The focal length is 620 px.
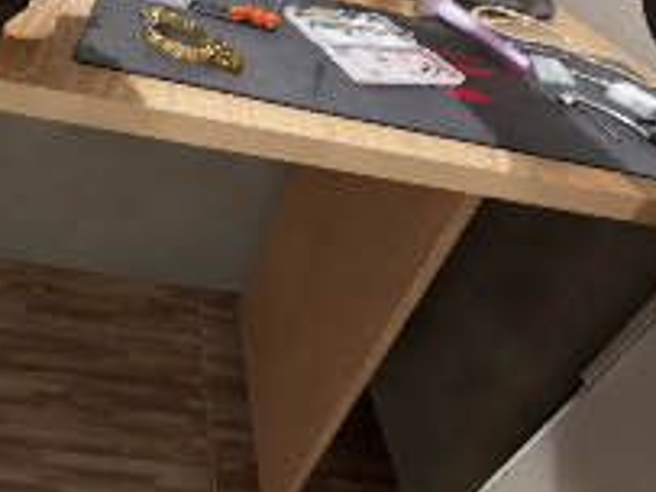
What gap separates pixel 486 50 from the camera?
0.67 meters

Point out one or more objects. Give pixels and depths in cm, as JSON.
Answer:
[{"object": "black desk mat", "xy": [538, 118], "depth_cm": 56.8}, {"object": "lavender makeup brush", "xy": [428, 4], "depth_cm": 68.6}, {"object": "gold wristwatch", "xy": [156, 17], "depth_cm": 42.1}]

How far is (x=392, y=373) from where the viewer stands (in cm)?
128.3

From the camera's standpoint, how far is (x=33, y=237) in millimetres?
1175

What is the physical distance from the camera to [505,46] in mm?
651

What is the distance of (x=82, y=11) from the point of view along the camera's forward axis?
1.438 ft

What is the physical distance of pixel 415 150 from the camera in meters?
0.45

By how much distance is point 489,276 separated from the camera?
1.05 m

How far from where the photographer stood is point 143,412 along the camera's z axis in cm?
109.7
